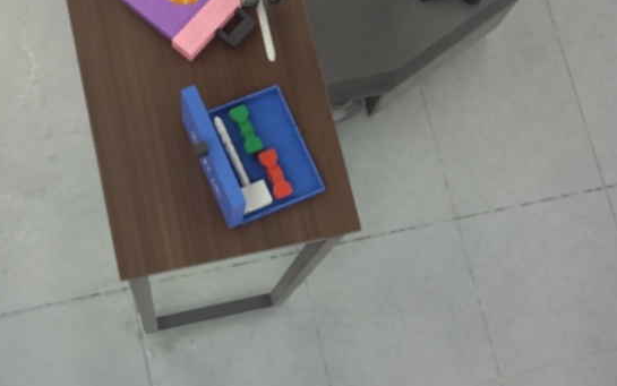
- Is the stick at column 254, row 193 at less than 9.4 feet from the camera?
- yes
- For this image, determine the depth of pixel column 264, row 362.
- roughly 7.0 feet
- How far is the red bow at column 282, row 185 to the green bow at column 247, row 134?
- roughly 0.3 feet
- Work out how far the slipcase at column 159, row 11 is from the camera's viewpoint.
- roughly 4.3 feet
- Which is closest to the camera between pixel column 256, row 383 and the blue box at column 290, row 155?
- the blue box at column 290, row 155
- Could you estimate how far the red bow at column 282, row 185 is from the camera?
- roughly 4.2 feet
- Estimate the depth separation of pixel column 366, row 70 relative to the green bow at column 247, row 134.
- roughly 2.4 feet
